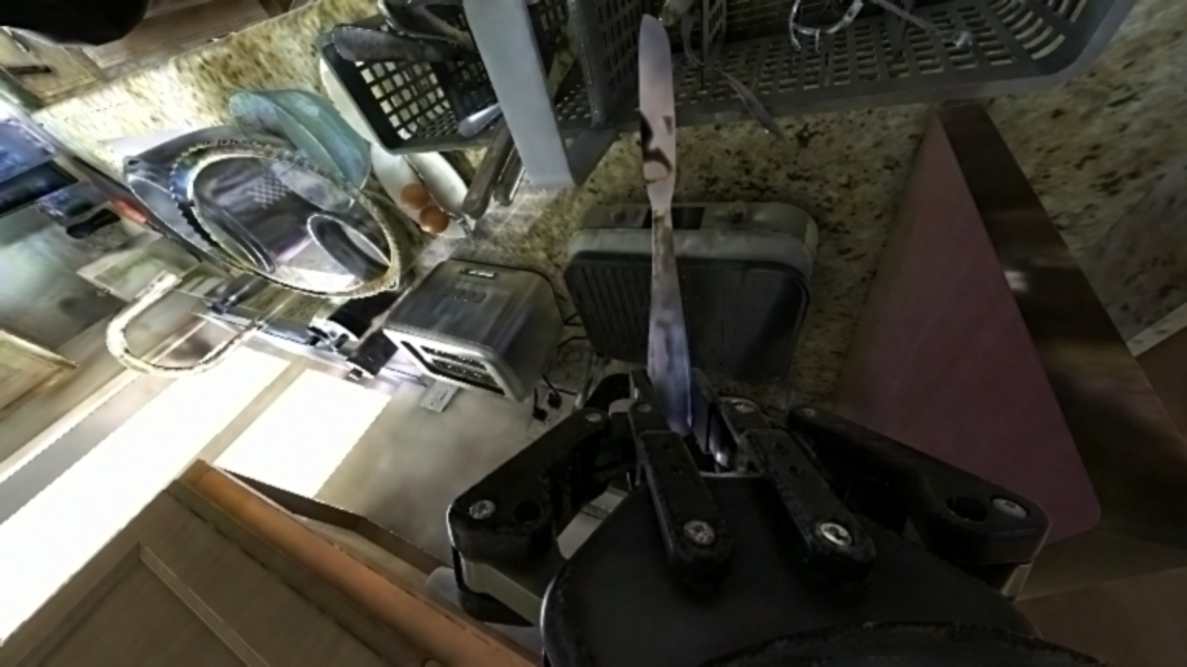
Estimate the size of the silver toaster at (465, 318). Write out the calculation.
Real size ~ 28.7 cm
Endpoints: (405, 299), (556, 347)
Apparent size = sqrt((556 - 405)**2 + (347 - 299)**2) = 158 px
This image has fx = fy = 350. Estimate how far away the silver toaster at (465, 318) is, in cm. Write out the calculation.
Distance from the camera = focal length * real size / apparent size = 350 * 28.7 / 158 = 63.6 cm
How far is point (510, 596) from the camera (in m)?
0.073
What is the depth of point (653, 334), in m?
0.158
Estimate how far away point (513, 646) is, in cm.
41.1
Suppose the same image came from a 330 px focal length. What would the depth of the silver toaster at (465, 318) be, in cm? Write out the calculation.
Distance from the camera = focal length * real size / apparent size = 330 * 28.7 / 158 = 59.9 cm
